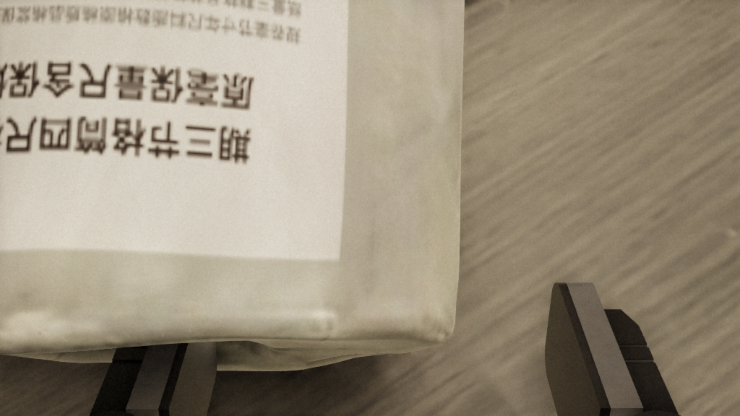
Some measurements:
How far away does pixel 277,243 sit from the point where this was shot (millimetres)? Maybe 115 millimetres.
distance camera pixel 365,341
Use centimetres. Looks like 13.0 centimetres.
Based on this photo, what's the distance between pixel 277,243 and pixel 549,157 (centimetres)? The distance is about 13.4 centimetres.
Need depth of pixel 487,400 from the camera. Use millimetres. It's 202 millimetres away.
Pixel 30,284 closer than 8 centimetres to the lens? no
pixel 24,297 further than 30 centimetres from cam no
